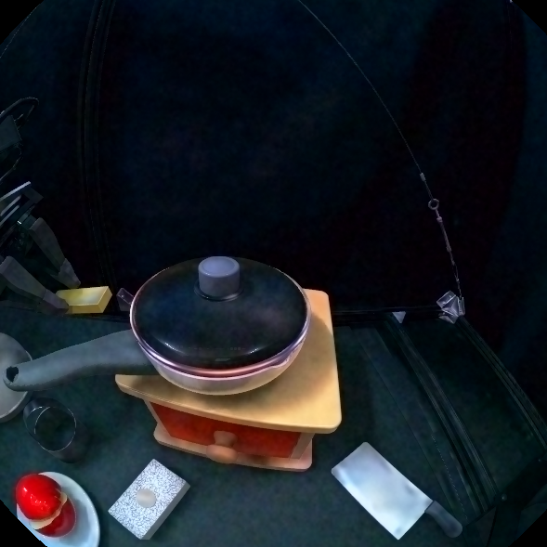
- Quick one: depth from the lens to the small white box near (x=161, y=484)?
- Approx. 136 mm.
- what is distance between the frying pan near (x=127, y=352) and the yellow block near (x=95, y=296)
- Approx. 112 mm.
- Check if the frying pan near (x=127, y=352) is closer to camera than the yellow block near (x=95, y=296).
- Yes.
